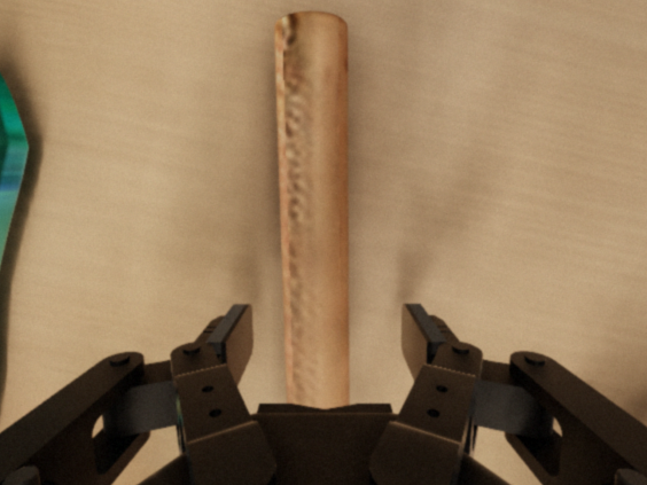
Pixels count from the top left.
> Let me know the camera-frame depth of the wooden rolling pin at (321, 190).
134 mm
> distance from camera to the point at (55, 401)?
85 mm
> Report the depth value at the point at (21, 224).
165 mm
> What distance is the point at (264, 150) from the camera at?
158 mm
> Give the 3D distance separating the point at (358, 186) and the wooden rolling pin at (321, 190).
33 mm
